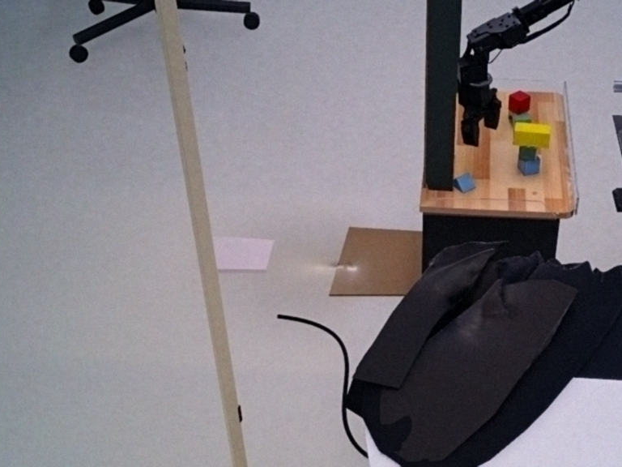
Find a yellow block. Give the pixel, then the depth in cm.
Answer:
(541, 131), 161.9 cm

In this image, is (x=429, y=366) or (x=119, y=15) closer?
(x=429, y=366)

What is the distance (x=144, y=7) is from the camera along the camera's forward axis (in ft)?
10.85

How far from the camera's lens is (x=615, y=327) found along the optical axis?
143.5cm

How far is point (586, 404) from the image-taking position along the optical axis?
51.82 inches

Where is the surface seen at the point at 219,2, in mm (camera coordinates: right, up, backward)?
(-310, 778, -3339)

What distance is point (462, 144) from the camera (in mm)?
1763

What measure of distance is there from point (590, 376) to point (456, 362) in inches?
7.61

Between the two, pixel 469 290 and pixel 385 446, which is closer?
pixel 385 446

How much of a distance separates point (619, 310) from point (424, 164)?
15.76 inches

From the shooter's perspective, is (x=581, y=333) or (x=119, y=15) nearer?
(x=581, y=333)

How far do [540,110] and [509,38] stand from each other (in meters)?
0.38

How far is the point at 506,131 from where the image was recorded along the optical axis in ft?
5.87

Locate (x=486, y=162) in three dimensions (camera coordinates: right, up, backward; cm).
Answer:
(30.7, 12.4, -171.4)

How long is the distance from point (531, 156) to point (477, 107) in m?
0.14

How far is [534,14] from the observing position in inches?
59.15

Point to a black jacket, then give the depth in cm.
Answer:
(454,370), 133.5 cm

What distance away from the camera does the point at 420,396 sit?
131.6 centimetres

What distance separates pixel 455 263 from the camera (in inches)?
57.79
